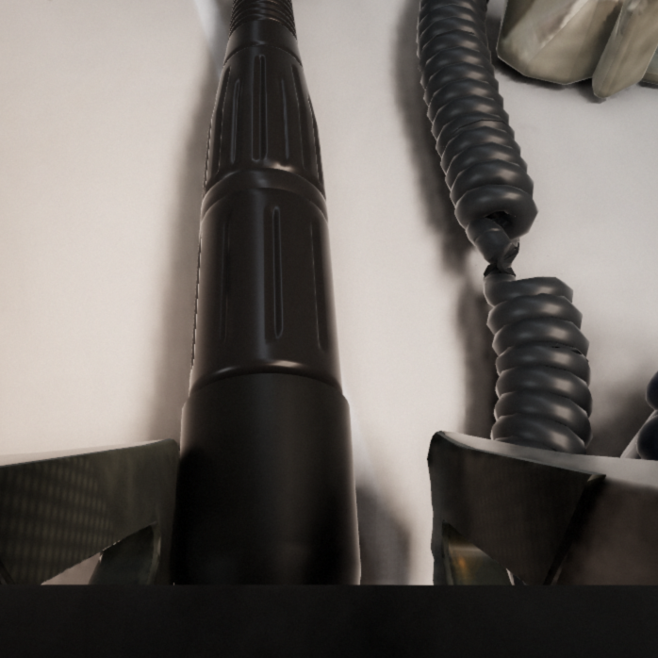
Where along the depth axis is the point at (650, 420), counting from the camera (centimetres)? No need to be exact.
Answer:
10 centimetres
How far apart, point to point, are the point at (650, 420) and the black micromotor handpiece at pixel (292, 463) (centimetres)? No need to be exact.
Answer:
5 centimetres
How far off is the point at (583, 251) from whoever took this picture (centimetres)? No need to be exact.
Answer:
14 centimetres
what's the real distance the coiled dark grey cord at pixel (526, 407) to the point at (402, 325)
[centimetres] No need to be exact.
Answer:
3 centimetres
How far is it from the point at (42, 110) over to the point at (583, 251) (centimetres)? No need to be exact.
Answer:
12 centimetres
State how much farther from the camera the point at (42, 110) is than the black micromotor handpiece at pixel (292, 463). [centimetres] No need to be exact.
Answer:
7 centimetres
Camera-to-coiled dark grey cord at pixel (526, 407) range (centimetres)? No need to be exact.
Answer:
11 centimetres
